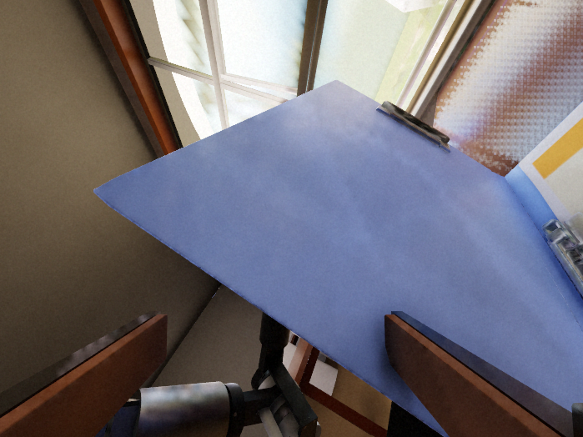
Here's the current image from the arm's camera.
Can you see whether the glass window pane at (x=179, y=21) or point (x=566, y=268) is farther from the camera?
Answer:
The glass window pane at (x=179, y=21), it's more distant.
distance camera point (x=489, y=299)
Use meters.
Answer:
Maybe 0.115m.
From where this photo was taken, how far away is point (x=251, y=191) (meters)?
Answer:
0.096m.
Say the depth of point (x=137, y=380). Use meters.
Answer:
0.056m.
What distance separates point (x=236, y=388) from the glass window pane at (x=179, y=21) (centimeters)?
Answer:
My estimate is 192.4cm.
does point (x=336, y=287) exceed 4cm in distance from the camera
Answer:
Yes.
